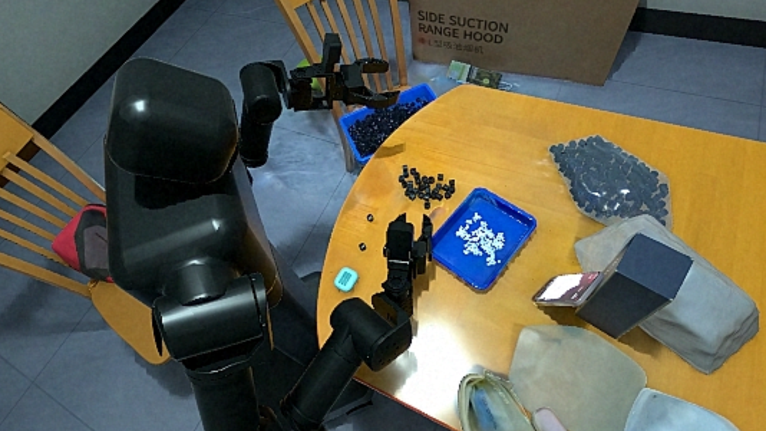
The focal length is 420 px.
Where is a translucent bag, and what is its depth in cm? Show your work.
Pixel: (588, 365)
Edges: (556, 414), (594, 333)
Size in pixels = sqrt((594 - 556)^2 + (414 - 333)^2) = 89 px
True size: about 17.0 cm
Depth = focal length * true size / size in pixels = 420 * 17.0 / 89 = 80.2 cm
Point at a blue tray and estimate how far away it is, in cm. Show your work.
Pixel: (498, 217)
Edges: (453, 213), (510, 258)
Size in pixels = sqrt((510 - 453)^2 + (258 - 213)^2) = 73 px
True size: about 16.2 cm
Depth = focal length * true size / size in pixels = 420 * 16.2 / 73 = 93.2 cm
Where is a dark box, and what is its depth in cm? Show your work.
Pixel: (633, 277)
Edges: (606, 267), (663, 307)
Size in pixels = sqrt((663 - 606)^2 + (307 - 267)^2) = 70 px
True size: about 11.1 cm
Depth = focal length * true size / size in pixels = 420 * 11.1 / 70 = 66.6 cm
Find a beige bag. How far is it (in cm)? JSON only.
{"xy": [498, 423], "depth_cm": 72.9}
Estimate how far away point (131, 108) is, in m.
0.480
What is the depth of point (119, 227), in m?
0.575
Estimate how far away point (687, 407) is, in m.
0.661
